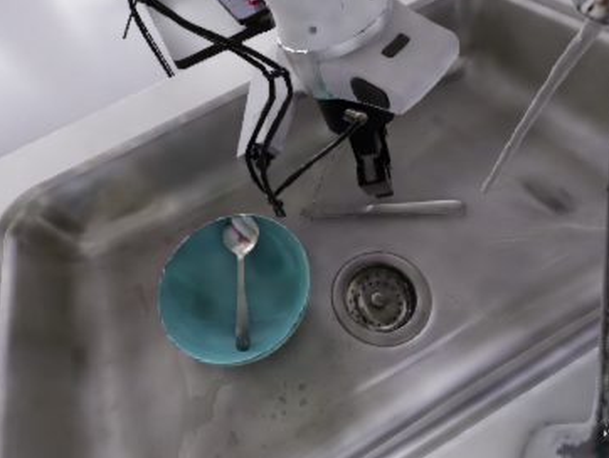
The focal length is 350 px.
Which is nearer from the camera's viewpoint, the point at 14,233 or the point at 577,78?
the point at 14,233

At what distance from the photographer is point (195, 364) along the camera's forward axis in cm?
41.4

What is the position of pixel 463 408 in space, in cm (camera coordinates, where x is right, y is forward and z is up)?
(10.5, 25.1, -11.8)

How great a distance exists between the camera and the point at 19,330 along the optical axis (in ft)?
1.14

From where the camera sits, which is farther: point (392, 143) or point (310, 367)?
point (392, 143)

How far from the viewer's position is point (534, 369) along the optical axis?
0.25 metres

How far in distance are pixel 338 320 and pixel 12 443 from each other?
322 mm

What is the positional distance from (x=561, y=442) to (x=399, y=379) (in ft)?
0.65

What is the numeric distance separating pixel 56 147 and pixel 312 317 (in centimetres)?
41.2

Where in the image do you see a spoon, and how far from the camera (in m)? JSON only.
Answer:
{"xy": [241, 243], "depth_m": 0.423}

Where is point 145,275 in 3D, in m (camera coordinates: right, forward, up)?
(-0.227, 0.479, -0.061)

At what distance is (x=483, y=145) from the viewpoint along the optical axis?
19.72 inches

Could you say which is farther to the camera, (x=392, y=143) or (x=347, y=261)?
(x=392, y=143)

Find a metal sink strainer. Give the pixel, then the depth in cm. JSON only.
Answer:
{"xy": [381, 308], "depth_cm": 45.1}

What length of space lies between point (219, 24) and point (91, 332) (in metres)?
0.57

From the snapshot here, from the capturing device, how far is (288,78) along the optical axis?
212 millimetres

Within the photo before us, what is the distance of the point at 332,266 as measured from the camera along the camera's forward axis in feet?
1.50

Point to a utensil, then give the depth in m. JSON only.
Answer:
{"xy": [444, 206], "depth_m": 0.463}

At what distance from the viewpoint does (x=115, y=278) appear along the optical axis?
48.2 centimetres

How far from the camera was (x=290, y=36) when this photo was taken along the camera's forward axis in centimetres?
23.5
